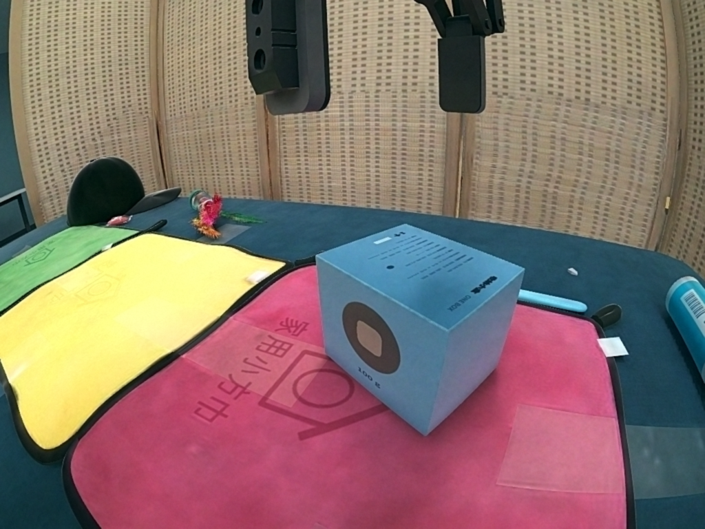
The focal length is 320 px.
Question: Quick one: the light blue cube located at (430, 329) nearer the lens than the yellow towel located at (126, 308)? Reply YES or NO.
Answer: YES

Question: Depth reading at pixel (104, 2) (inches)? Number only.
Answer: 21.7

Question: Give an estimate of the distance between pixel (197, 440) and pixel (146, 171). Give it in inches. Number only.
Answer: 43.6

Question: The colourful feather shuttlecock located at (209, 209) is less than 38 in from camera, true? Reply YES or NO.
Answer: YES

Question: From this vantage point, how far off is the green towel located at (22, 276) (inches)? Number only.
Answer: 12.1

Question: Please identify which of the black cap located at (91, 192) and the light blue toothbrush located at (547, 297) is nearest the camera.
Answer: light blue toothbrush

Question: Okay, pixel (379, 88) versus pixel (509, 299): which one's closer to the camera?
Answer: pixel (509, 299)

